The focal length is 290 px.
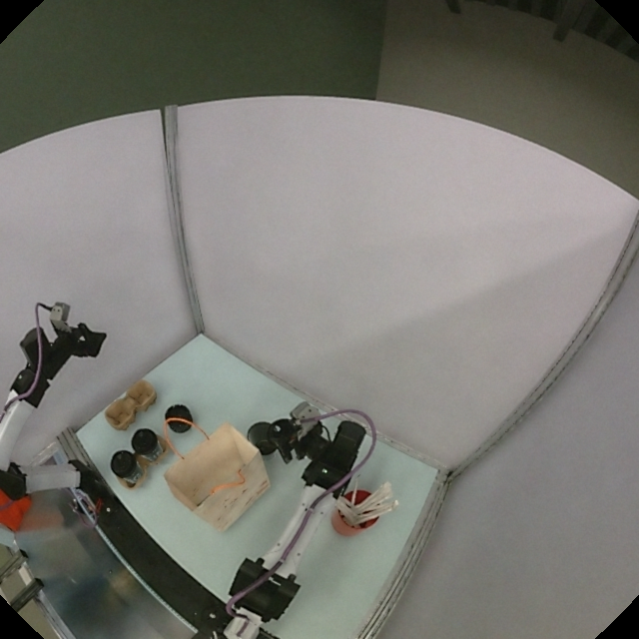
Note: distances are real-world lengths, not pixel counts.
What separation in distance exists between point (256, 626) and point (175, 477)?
382mm

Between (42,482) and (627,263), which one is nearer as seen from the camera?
(627,263)

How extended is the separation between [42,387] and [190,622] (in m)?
0.69

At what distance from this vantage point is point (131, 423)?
0.83 meters

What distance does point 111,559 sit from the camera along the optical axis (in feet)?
1.55

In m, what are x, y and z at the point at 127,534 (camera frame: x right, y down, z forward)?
(-0.562, 0.629, 0.550)

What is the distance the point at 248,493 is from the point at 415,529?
0.51 m

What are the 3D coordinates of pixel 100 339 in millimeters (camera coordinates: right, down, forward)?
(-581, 54, 617)

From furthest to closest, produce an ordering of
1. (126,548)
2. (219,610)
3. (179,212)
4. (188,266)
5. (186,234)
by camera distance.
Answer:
1. (188,266)
2. (186,234)
3. (179,212)
4. (126,548)
5. (219,610)

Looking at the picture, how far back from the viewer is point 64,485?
0.47 m

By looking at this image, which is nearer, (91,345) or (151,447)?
(91,345)

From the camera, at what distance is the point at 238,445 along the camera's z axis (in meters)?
0.72

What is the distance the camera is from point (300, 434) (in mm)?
567

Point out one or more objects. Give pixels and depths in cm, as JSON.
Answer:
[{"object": "black cup lid", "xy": [146, 441], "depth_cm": 69.8}, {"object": "black sip lid", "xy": [129, 460], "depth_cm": 64.0}, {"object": "beige paper takeout bag", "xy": [219, 460], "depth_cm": 69.4}, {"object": "pulp cup carrier", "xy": [117, 405], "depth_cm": 82.6}]

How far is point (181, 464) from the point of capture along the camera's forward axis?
0.56 m

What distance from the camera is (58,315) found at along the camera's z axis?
0.48 meters

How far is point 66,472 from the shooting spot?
1.601 ft

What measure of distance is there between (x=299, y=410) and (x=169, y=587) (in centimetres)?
65.5
